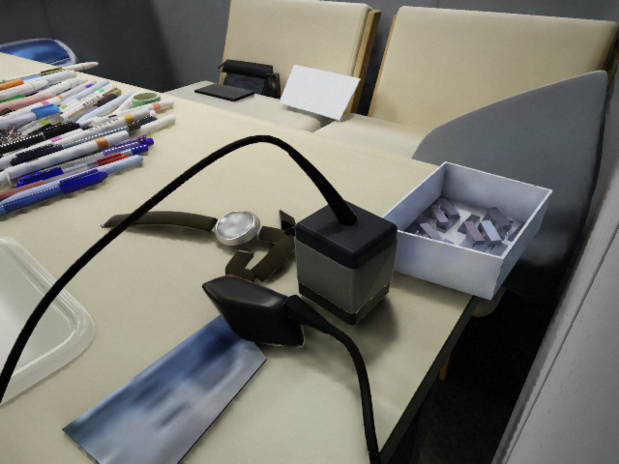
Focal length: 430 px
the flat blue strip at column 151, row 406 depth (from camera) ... 0.240 metres.
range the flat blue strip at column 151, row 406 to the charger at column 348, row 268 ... 0.136 metres.
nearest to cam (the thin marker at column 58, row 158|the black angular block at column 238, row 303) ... The black angular block.
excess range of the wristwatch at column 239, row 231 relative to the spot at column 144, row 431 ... 0.130 metres.
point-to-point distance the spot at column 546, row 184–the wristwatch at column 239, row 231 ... 0.579 metres.
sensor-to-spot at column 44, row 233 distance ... 0.387 metres.
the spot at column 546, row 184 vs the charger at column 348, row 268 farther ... The spot at column 546, row 184.
